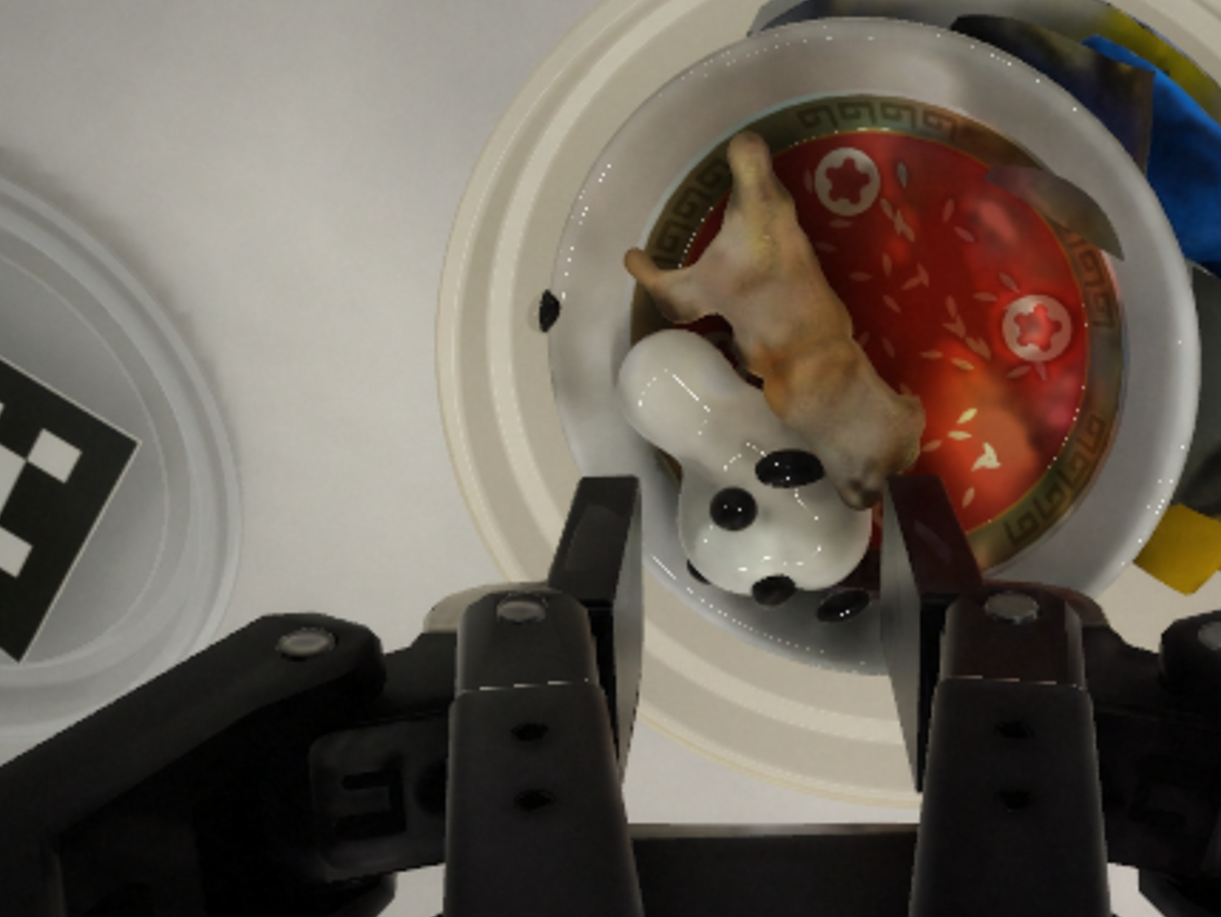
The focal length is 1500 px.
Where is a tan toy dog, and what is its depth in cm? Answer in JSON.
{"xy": [824, 381], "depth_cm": 18.6}
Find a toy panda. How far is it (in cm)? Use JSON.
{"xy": [745, 472], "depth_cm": 19.2}
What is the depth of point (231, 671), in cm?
12.6
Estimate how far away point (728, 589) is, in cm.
19.9
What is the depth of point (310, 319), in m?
0.262
